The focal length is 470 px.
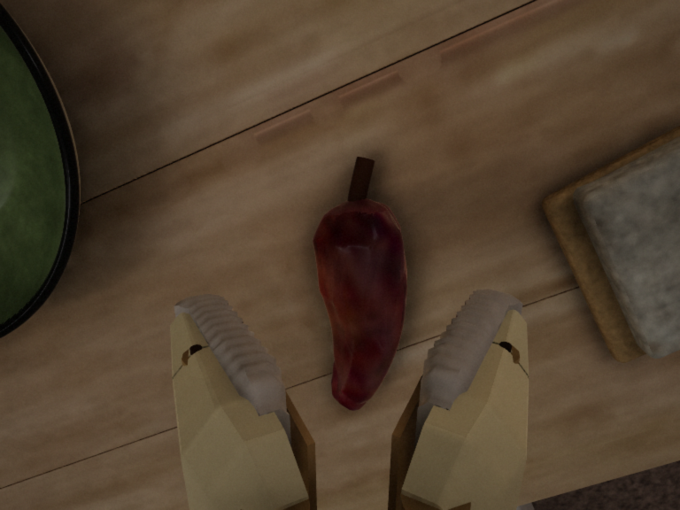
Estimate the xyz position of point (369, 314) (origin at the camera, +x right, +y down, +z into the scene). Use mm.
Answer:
(15, 31, 244)

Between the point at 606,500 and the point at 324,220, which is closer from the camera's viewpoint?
the point at 324,220

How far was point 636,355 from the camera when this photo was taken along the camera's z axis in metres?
0.27

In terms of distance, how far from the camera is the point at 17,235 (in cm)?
25.3

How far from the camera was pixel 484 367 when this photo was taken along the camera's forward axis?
0.11m

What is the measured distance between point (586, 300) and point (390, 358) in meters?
0.12

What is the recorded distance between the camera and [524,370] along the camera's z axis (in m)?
0.13

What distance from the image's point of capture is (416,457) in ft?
0.29

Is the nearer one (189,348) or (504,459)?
(504,459)

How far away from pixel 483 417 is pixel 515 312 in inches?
2.77

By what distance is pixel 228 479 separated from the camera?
0.09 metres

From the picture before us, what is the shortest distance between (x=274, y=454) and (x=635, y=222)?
8.48 inches

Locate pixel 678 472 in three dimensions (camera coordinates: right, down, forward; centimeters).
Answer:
(64.1, 41.1, 88.9)

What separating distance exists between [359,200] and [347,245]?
0.94 inches

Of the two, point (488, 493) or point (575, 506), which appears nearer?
point (488, 493)

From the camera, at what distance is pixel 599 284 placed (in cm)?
25.6

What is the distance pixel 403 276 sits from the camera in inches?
9.63

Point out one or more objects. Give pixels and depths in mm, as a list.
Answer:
- dark red pepper [359,324]: 249 mm
